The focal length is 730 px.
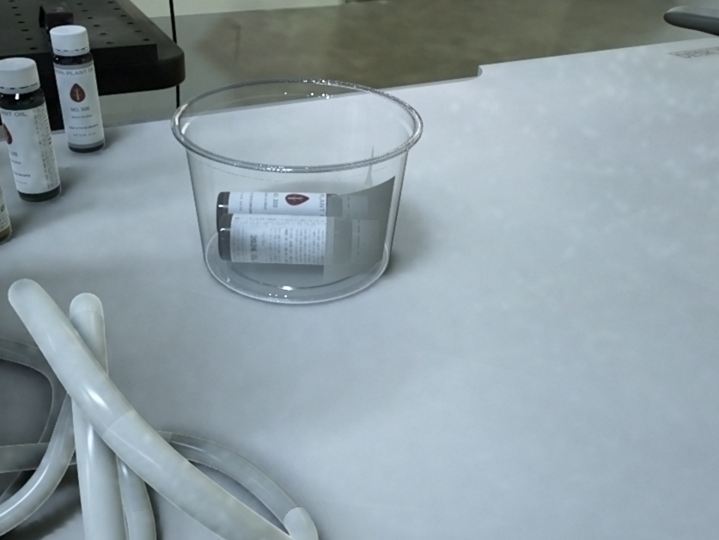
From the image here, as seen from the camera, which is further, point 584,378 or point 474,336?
point 474,336

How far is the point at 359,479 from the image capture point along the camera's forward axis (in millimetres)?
254

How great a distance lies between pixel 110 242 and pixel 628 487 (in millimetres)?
271

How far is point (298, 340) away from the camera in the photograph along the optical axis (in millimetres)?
317

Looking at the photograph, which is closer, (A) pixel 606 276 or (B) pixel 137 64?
(A) pixel 606 276

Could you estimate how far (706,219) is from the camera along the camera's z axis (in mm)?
430

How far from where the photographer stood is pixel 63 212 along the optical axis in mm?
404

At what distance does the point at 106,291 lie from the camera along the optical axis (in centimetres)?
34.1

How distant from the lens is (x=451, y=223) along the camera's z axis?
414 millimetres

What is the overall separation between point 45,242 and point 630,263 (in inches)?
12.08

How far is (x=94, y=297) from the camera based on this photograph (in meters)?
0.18

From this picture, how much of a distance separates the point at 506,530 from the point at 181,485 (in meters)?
0.14

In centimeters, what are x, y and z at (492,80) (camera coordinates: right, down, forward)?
(11.7, -16.7, 63.9)

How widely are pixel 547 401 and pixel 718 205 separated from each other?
228mm

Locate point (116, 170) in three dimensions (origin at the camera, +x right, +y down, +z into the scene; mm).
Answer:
(-154, -63, 454)

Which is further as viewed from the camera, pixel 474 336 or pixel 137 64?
pixel 137 64

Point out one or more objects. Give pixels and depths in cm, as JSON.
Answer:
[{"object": "clear plastic container", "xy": [266, 144], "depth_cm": 39.6}, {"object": "white vial", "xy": [70, 75], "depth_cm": 44.3}, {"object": "coiled light grey cable", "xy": [113, 440], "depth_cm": 13.9}]

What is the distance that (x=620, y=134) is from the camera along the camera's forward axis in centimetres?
54.0
